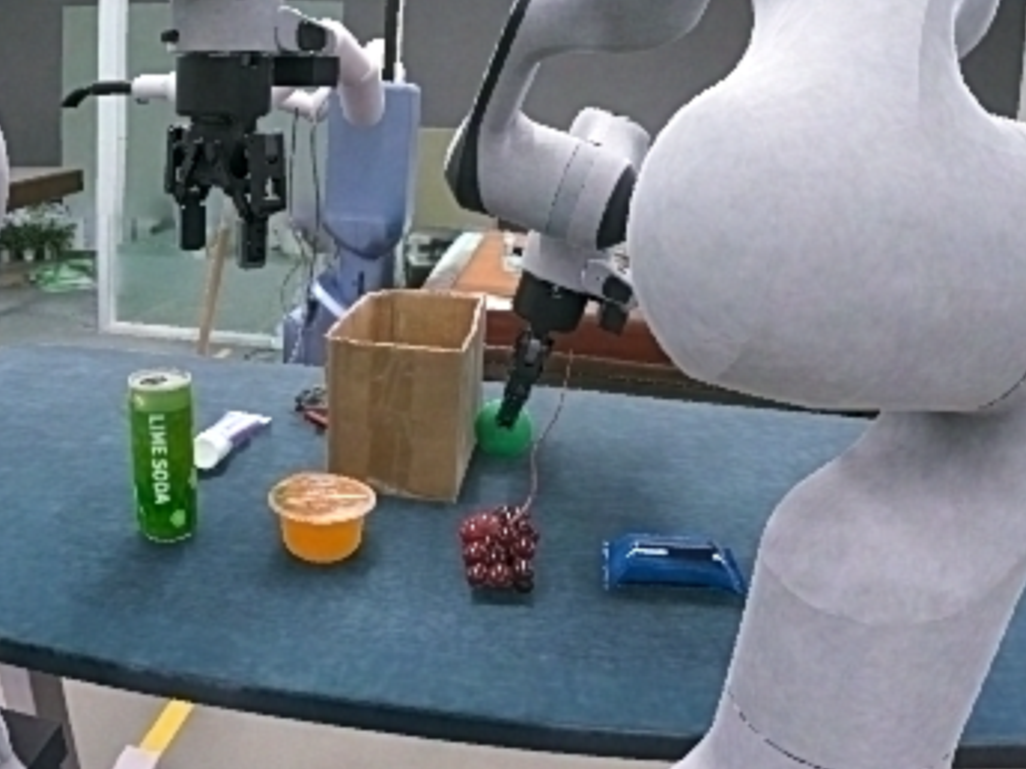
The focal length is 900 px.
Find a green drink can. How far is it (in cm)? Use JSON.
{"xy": [156, 508], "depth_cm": 74.9}
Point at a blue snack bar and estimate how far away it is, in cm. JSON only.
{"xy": [657, 561], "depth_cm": 72.8}
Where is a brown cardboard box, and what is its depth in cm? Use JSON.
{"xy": [430, 371], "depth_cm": 83.2}
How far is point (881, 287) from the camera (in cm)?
23.1
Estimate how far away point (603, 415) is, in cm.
114.5
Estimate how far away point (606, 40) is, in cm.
62.2
